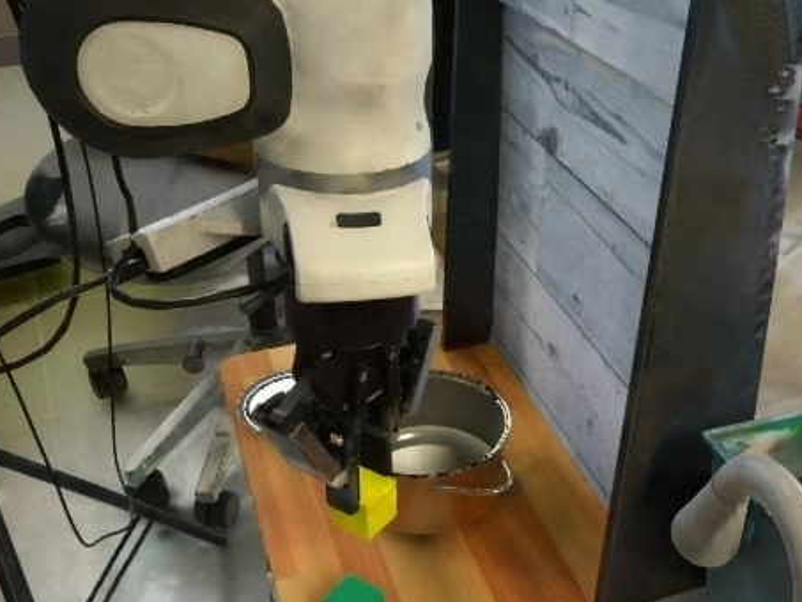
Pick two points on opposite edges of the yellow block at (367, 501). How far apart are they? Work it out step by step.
True size ≈ 3.8 cm
Endpoints: (352, 532), (380, 476)
Size in pixels = √((380 − 352)² + (532 − 476)²) = 63 px
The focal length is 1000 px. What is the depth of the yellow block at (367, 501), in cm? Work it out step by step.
Distance = focal length × true size / size in pixels = 1000 × 3.8 / 63 = 60.3 cm
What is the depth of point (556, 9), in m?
0.678
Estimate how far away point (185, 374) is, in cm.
188.0
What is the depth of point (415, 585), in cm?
68.9
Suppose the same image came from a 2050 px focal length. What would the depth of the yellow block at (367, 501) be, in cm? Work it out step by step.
Distance = focal length × true size / size in pixels = 2050 × 3.8 / 63 = 123.7 cm
